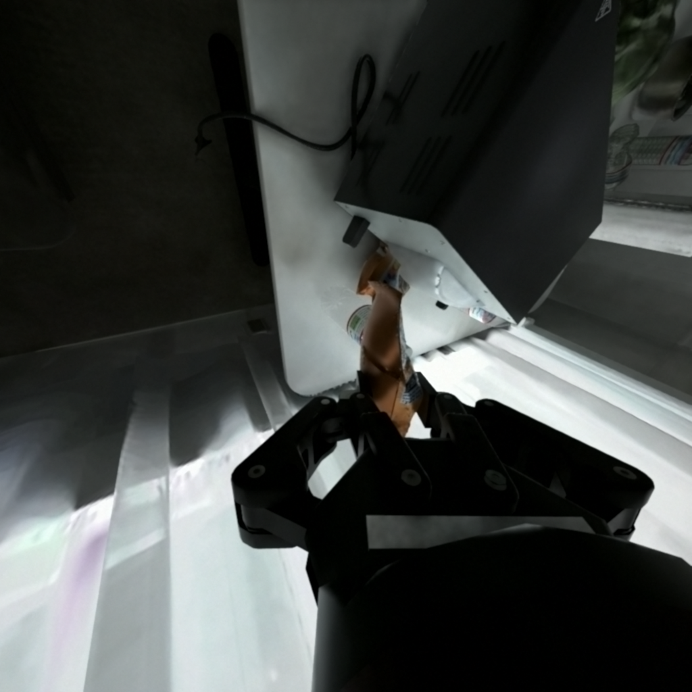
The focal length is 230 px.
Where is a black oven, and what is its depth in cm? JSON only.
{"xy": [488, 213], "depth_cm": 22.6}
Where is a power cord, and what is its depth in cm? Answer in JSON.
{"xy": [353, 137], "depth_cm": 29.7}
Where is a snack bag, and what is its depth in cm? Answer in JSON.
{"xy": [389, 347], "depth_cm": 11.3}
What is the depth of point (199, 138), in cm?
34.0
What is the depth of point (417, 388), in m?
0.132
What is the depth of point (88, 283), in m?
0.795
